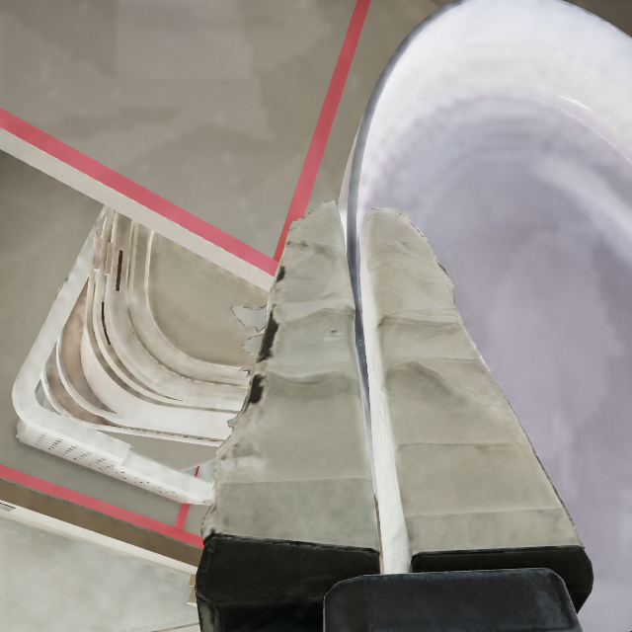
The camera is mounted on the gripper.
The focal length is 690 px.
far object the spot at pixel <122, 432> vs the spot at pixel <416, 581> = the spot at pixel <122, 432>
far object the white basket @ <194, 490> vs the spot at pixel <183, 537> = the spot at pixel <183, 537>
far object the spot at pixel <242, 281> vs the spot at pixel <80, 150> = the spot at pixel <242, 281>
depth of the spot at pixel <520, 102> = 20.3 cm
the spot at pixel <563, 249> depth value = 19.3 cm
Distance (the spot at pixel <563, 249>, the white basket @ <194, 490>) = 39.1 cm
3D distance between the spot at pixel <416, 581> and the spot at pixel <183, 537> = 68.9 cm
